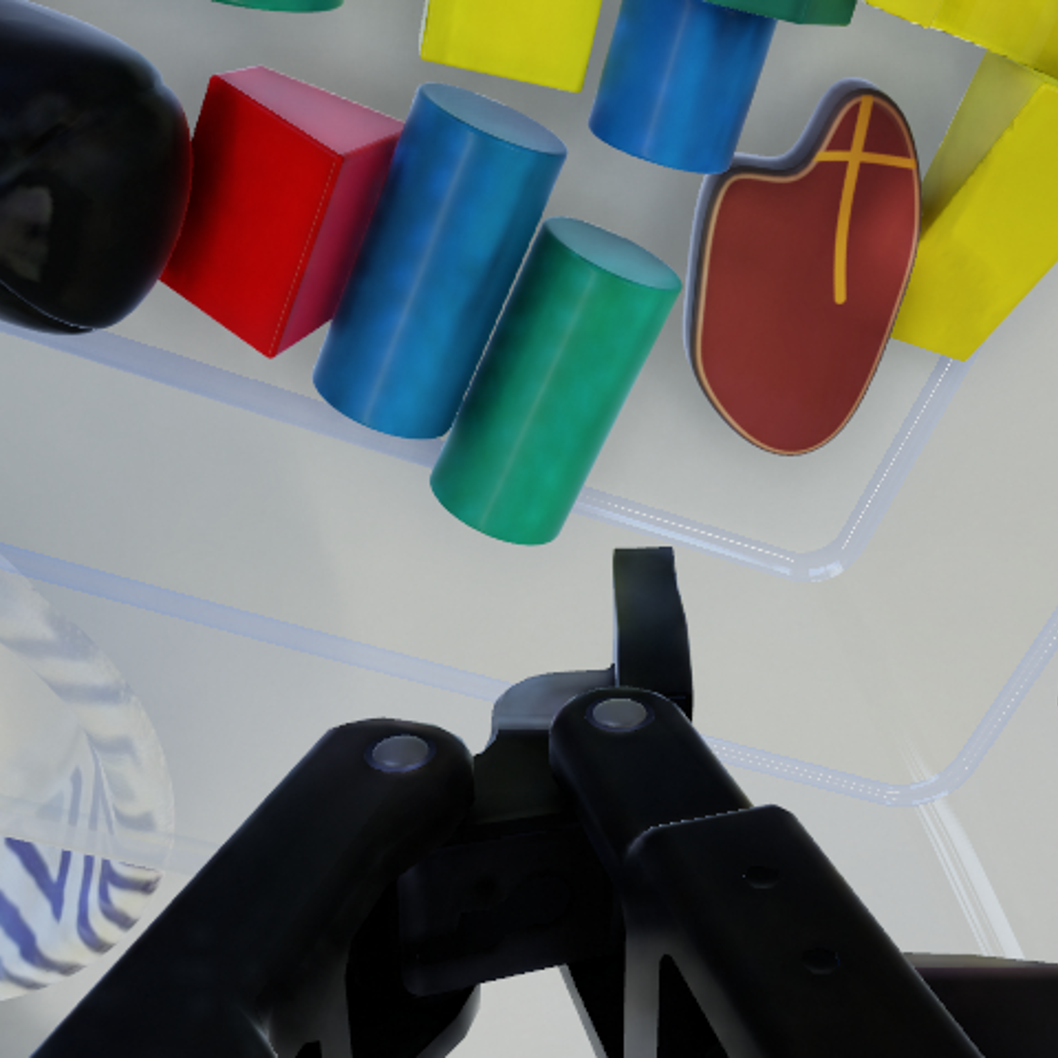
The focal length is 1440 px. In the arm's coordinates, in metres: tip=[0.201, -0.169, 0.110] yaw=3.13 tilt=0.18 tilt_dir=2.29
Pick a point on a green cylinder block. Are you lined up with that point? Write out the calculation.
Green cylinder block: at (587, 294)
Where the gripper would land: (677, 235)
Gap right in the picture ≈ -0.022 m
Gap up in the picture ≈ -0.001 m
Picture right, in the arm's axes = (cos(yaw), sin(yaw)) = (cos(3.13), sin(3.13)) = (-1.000, 0.012)
Picture up, in the arm's axes = (-sin(yaw), cos(yaw)) = (-0.012, -1.000)
Move = gap right × picture right + gap up × picture up = -0.022 × (-1.000, 0.012) + (-0.001) × (-0.012, -1.000) = (0.022, 0.001) m
Target = tip + move = (0.201, -0.169) + (0.022, 0.001) = (0.223, -0.168) m
Distance to move = √(0.022² + 0.001²) = 0.022 m
Lined up (within 0.02 m)? 0.022 ≥ 0.02, so no
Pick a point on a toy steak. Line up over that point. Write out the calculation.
Toy steak: at (849, 181)
Where the gripper would land: (677, 235)
Gap right in the picture ≈ 0.031 m
Gap up in the picture ≈ 0.013 m
Picture right, in the arm's axes = (cos(yaw), sin(yaw)) = (cos(3.13), sin(3.13)) = (-1.000, 0.012)
Picture up, in the arm's axes = (-sin(yaw), cos(yaw)) = (-0.012, -1.000)
Move = gap right × picture right + gap up × picture up = 0.031 × (-1.000, 0.012) + 0.013 × (-0.012, -1.000) = (-0.031, -0.013) m
Target = tip + move = (0.201, -0.169) + (-0.031, -0.013) = (0.170, -0.182) m
Distance to move = √((-0.031)² + (-0.013)²) = 0.034 m
Lined up to begin with (within 0.02 m)? 0.034 ≥ 0.02, so no
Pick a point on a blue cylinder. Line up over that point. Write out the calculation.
Blue cylinder: at (428, 212)
Where the gripper would land: (677, 235)
Gap right in the picture ≈ -0.050 m
Gap up in the picture ≈ 0.014 m
Picture right, in the arm's axes = (cos(yaw), sin(yaw)) = (cos(3.13), sin(3.13)) = (-1.000, 0.012)
Picture up, in the arm's axes = (-sin(yaw), cos(yaw)) = (-0.012, -1.000)
Move = gap right × picture right + gap up × picture up = -0.050 × (-1.000, 0.012) + 0.014 × (-0.012, -1.000) = (0.050, -0.015) m
Target = tip + move = (0.201, -0.169) + (0.050, -0.015) = (0.251, -0.184) m
Distance to move = √(0.050² + (-0.015)²) = 0.052 m
Lined up to begin with (within 0.02 m)? 0.052 ≥ 0.02, so no
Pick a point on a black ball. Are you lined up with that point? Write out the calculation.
Black ball: at (78, 131)
Where the gripper would land: (677, 235)
Gap right in the picture ≈ -0.101 m
Gap up in the picture ≈ 0.036 m
Picture right, in the arm's axes = (cos(yaw), sin(yaw)) = (cos(3.13), sin(3.13)) = (-1.000, 0.012)
Picture up, in the arm's axes = (-sin(yaw), cos(yaw)) = (-0.012, -1.000)
Move = gap right × picture right + gap up × picture up = -0.101 × (-1.000, 0.012) + 0.036 × (-0.012, -1.000) = (0.101, -0.037) m
Target = tip + move = (0.201, -0.169) + (0.101, -0.037) = (0.302, -0.206) m
Distance to move = √(0.101² + (-0.037)²) = 0.108 m
Lined up (within 0.02 m)? 0.108 ≥ 0.02, so no
